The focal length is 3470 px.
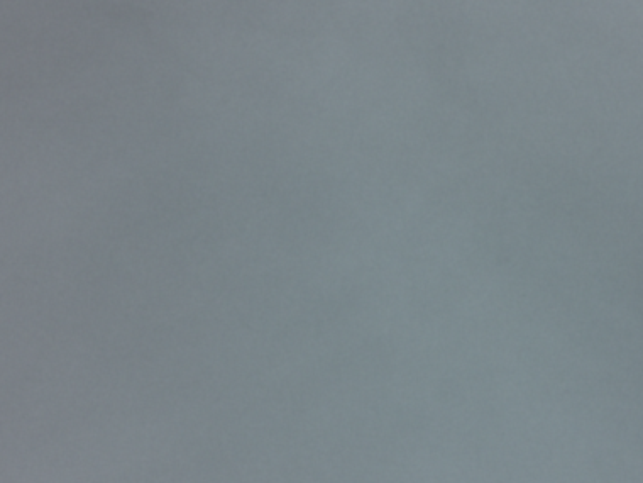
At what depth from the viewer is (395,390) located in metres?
0.52

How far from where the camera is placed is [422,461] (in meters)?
0.51

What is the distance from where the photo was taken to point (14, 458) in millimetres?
525

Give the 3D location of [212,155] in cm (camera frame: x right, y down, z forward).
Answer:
(-1.8, -1.4, 57.0)

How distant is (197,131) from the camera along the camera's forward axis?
575 millimetres

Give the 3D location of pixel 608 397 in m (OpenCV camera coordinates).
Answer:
(0.043, 0.023, 0.516)

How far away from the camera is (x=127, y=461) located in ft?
1.71

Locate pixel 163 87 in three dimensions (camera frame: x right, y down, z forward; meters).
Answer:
(-0.027, -0.026, 0.585)

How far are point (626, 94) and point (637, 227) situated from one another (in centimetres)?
3.3

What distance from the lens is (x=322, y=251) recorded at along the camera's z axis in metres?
0.55

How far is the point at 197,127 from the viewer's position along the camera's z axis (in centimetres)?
57.6

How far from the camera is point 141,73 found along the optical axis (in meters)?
0.59

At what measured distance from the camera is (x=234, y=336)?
53.7cm
